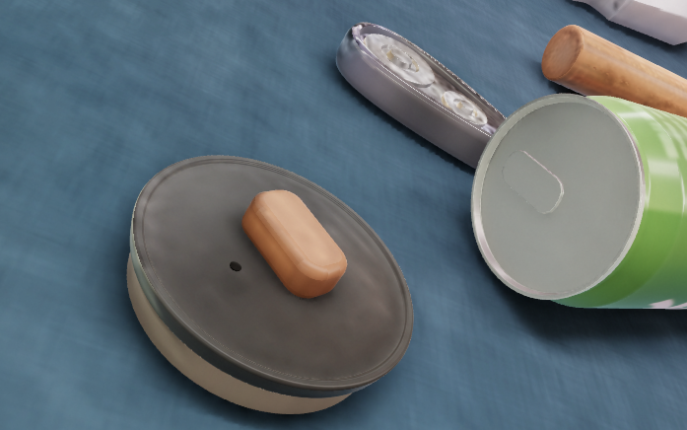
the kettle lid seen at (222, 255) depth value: 0.132 meters
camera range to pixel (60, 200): 0.142 meters
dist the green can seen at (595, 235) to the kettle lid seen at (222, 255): 0.092 meters
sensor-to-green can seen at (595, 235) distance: 0.175 meters
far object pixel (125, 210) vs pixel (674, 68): pixel (674, 68)
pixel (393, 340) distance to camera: 0.140 meters
